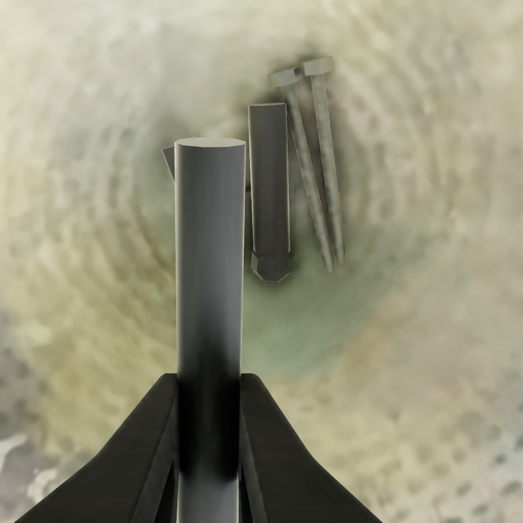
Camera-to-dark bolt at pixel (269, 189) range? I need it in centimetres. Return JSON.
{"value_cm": 26.1}
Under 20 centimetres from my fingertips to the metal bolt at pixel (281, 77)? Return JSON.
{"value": true}
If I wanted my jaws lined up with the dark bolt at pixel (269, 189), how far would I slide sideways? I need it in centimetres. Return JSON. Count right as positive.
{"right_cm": 2.1}
